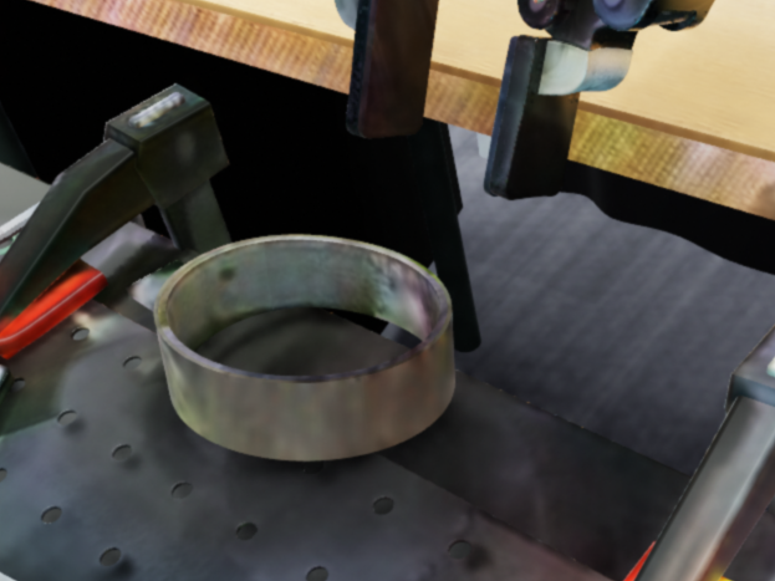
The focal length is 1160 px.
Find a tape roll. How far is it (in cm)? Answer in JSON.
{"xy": [325, 278], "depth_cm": 36.6}
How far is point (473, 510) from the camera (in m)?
0.293
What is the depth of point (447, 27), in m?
0.448
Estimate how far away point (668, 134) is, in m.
0.389
